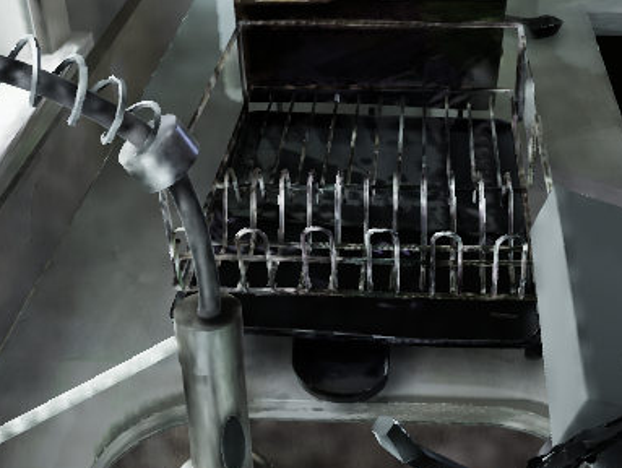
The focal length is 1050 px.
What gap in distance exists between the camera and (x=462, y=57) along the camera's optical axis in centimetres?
116.5

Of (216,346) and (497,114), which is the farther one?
(497,114)

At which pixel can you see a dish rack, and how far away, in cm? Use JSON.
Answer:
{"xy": [330, 212], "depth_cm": 103.3}

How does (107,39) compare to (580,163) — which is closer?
(580,163)

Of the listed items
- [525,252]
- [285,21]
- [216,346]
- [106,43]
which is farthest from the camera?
[106,43]

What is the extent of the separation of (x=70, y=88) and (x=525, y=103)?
74.1 centimetres

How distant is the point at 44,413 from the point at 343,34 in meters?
0.743

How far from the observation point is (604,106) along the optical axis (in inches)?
52.58

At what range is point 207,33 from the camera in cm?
159.7

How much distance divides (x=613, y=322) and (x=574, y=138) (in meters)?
0.984

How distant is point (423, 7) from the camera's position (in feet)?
3.731

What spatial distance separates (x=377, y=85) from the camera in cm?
118.4

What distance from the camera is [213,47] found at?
1547mm

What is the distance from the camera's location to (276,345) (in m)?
0.943

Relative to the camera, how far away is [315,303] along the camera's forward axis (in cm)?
90.8

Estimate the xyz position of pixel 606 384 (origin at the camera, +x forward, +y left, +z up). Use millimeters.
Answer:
(285, -82, -42)

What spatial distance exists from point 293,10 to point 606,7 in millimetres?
696

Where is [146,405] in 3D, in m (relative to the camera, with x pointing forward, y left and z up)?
(0.882, 0.136, -0.143)
